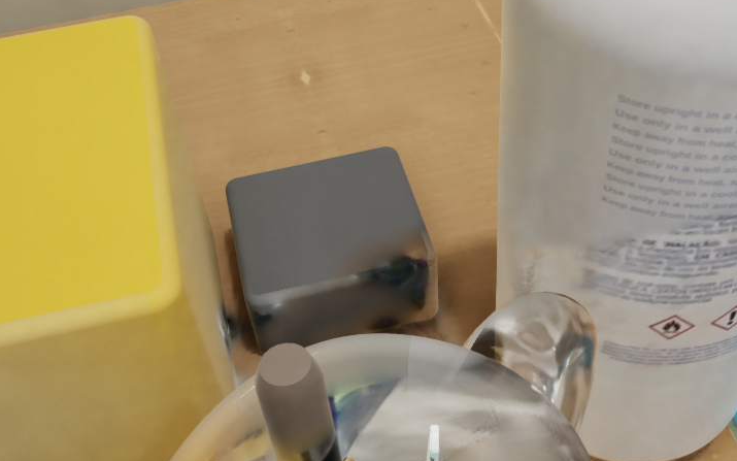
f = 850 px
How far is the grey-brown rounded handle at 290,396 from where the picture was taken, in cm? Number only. 12.7
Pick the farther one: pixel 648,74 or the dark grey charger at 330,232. dark grey charger at 330,232
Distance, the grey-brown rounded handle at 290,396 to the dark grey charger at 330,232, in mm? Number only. 177
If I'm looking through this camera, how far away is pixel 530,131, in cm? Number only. 18.7
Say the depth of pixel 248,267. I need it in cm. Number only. 29.4
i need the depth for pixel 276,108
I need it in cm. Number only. 40.2
